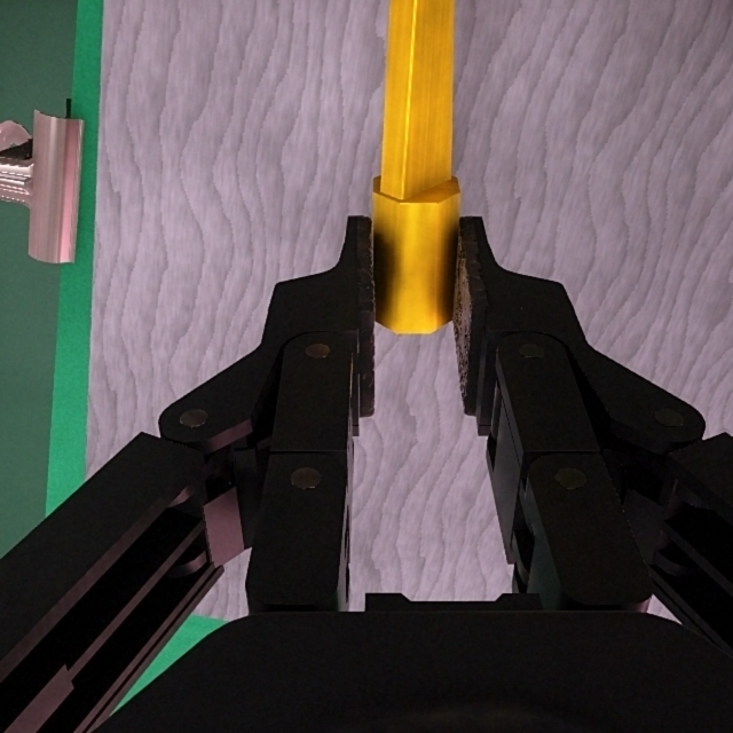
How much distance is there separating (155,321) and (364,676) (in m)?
0.181

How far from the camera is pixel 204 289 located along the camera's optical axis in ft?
0.764

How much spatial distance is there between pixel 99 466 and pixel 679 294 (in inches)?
7.35

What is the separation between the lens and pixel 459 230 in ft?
0.502

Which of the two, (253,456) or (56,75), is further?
(56,75)

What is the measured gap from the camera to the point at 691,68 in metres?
0.198

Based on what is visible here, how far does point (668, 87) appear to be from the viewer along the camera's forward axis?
7.90 inches

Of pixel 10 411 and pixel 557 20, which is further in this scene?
pixel 10 411

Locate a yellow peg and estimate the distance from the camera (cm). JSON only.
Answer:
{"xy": [422, 226], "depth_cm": 14.6}

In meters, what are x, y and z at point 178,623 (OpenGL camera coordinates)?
(-0.024, -0.033, -0.106)

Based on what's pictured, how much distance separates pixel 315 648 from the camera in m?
0.076

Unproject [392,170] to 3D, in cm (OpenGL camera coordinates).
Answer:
(0.5, 3.5, -14.3)

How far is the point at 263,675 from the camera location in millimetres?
74

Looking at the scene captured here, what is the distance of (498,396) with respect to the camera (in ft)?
0.401

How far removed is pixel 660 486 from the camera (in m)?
0.107

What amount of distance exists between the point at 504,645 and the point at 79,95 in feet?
1.199

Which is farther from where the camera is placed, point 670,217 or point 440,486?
point 440,486

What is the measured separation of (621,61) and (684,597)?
5.56 inches
